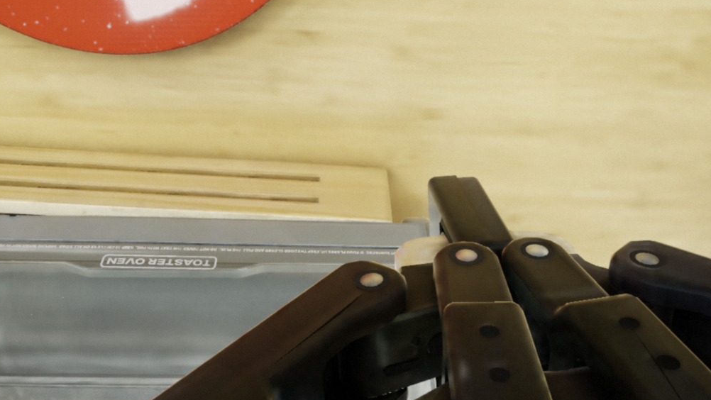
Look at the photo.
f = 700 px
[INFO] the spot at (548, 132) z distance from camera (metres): 0.451
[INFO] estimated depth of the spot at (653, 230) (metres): 0.493
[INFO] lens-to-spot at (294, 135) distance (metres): 0.449
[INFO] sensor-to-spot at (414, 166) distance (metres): 0.462
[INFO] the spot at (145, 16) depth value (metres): 0.386
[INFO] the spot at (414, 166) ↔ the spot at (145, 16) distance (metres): 0.190
